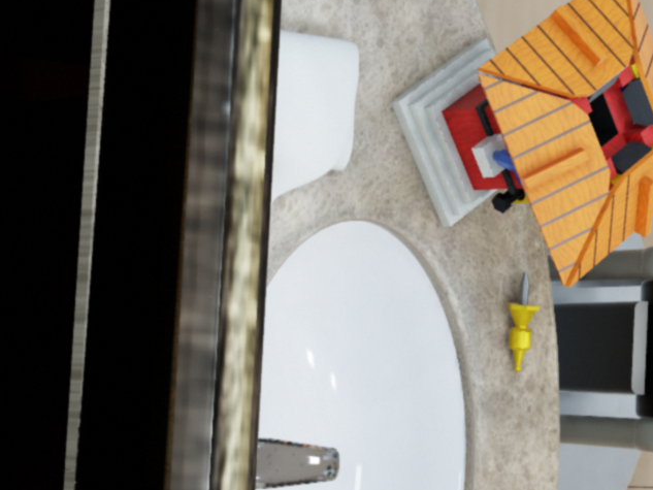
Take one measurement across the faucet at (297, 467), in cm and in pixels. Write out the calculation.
Physical size ≈ 3.6 cm
Edge pixels: (297, 442), (297, 484)
Size in the image = 484 - 442 = 42 px
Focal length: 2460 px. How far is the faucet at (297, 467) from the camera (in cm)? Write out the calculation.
Depth = focal length * physical size / size in the image = 2460 * 3.6 / 42 = 210.9 cm
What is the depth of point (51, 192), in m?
2.731
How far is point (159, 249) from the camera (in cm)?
207.8
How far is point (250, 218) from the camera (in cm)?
206.1
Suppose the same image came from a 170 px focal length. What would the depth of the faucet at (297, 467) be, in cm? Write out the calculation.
Depth = focal length * physical size / size in the image = 170 * 3.6 / 42 = 14.6 cm
